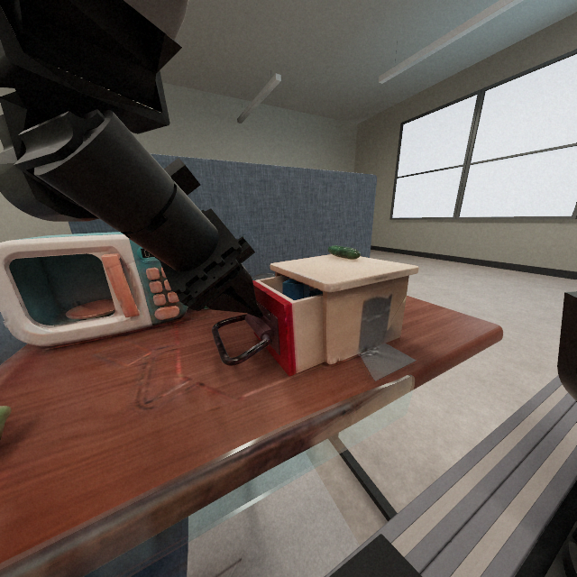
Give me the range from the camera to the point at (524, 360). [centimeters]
131 cm.
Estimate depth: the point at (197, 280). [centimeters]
20 cm.
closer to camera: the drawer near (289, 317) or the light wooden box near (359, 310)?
The drawer.
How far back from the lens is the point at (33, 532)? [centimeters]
13 cm.
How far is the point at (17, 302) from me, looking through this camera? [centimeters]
28 cm.
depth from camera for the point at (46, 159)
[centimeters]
12 cm.
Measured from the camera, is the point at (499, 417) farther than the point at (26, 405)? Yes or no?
Yes.
